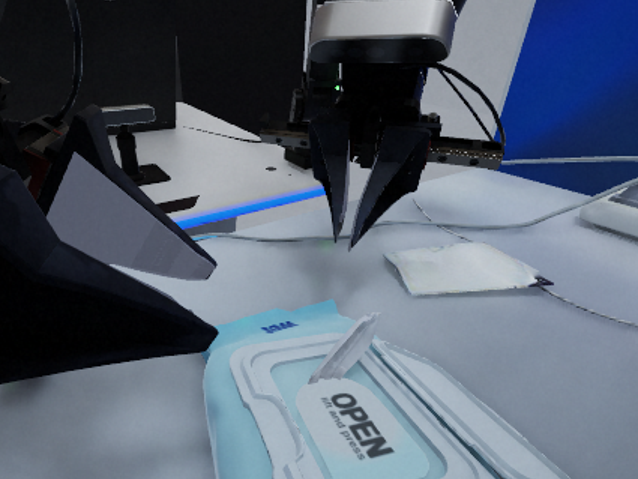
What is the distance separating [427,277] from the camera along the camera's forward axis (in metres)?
0.361

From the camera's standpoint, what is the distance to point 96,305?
0.335 feet

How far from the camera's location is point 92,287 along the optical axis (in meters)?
0.089

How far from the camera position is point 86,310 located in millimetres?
101

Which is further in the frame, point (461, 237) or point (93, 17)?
point (93, 17)

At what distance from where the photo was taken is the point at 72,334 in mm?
104

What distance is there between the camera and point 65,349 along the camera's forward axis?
0.336 ft

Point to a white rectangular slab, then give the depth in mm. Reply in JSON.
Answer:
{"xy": [472, 257], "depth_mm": 389}

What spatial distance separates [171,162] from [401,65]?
1.683 ft

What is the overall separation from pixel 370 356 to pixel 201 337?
4.26 inches

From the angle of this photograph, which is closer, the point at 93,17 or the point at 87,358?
the point at 87,358

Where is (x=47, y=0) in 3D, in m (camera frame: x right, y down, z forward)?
(-0.448, -0.392, 0.575)

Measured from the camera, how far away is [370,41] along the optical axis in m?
0.209

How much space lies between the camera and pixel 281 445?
14.1cm

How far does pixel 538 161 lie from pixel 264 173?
16.32 inches

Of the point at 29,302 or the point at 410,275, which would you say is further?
the point at 410,275

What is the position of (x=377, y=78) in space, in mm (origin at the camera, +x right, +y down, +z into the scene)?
(37, -107, 266)

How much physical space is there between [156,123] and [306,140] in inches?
26.42
